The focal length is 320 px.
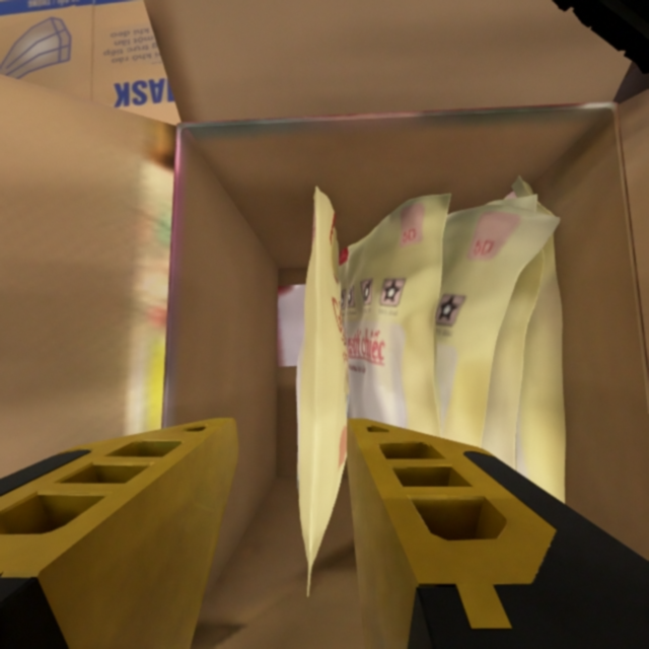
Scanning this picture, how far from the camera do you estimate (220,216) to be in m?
0.173

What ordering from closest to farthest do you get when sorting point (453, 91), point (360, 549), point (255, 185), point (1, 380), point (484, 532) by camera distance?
point (484, 532) → point (360, 549) → point (1, 380) → point (453, 91) → point (255, 185)

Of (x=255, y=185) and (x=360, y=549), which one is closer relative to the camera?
(x=360, y=549)

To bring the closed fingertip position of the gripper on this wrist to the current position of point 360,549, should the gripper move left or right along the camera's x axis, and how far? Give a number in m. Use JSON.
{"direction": "right", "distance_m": 0.018}

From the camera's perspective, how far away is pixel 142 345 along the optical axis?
0.382ft

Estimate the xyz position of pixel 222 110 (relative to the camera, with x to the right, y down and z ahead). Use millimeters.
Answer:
(-40, -85, 127)

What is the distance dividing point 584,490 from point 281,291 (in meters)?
0.264

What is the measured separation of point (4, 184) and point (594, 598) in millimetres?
163

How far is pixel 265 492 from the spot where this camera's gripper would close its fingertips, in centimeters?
20.3

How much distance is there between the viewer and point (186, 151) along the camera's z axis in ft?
0.444

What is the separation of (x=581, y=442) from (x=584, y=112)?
0.440 ft

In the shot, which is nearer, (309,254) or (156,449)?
(156,449)

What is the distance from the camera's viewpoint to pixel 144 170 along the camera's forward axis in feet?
0.402

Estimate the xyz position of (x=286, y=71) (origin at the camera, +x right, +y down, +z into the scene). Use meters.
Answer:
(-0.014, -0.093, 0.118)

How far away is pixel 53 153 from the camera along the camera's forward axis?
0.362 feet

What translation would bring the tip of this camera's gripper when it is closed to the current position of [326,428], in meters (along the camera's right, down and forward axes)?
(0.011, 0.022, 0.074)

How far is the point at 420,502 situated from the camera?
0.047m

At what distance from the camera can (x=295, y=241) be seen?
257mm

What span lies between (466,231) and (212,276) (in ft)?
0.473

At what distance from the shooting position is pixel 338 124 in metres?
0.130

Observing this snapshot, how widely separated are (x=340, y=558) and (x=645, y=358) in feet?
0.558

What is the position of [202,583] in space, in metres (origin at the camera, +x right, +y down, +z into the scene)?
(-0.027, 0.058, 0.072)

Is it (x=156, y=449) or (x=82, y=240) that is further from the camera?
(x=82, y=240)

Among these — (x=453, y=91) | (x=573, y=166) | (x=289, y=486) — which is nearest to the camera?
(x=453, y=91)

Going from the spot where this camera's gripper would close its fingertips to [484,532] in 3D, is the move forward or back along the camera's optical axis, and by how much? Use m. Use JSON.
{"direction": "back", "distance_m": 0.047}

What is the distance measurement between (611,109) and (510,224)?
55 mm

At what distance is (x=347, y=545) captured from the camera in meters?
0.192
